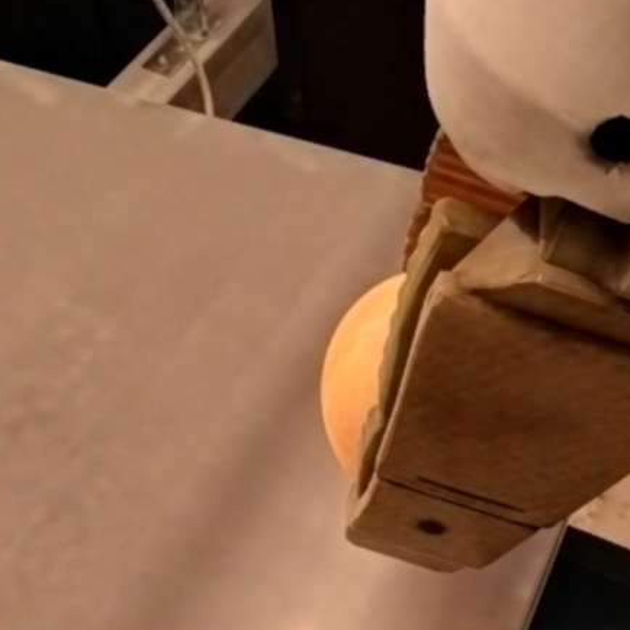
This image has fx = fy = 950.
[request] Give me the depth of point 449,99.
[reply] 13.1 cm
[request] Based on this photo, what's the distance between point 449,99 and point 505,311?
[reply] 3.2 cm
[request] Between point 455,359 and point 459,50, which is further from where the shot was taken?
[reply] point 455,359
